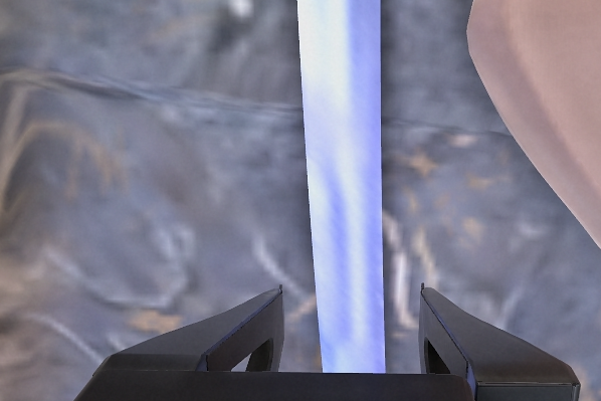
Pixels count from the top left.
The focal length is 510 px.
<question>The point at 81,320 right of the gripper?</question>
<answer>No.</answer>
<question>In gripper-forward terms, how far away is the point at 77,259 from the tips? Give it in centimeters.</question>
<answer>4.3</answer>
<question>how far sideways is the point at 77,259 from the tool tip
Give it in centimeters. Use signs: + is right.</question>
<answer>-11.4</answer>
